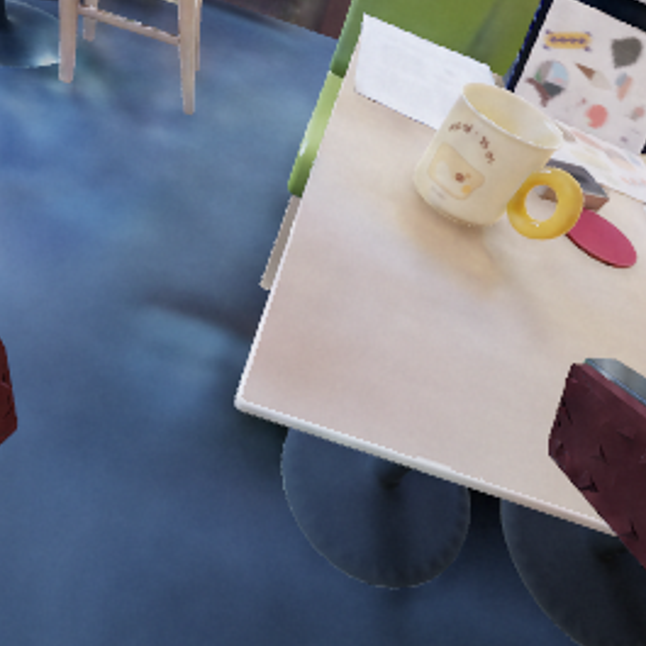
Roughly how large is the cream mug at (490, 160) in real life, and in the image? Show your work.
Actual size ≈ 13.7 cm
Edges: (436, 130), (581, 212)
Size in pixels = sqrt((581 - 436)^2 + (212 - 130)^2) = 167 px
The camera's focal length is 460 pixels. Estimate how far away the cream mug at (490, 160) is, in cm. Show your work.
Distance from the camera = focal length * actual size / size in pixels = 460 * 13.7 / 167 = 37.7 cm
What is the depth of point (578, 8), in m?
0.646
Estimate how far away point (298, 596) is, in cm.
87.7
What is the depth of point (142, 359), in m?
1.077
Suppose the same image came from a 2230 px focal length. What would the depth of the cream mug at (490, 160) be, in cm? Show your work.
Distance from the camera = focal length * actual size / size in pixels = 2230 * 13.7 / 167 = 182.9 cm
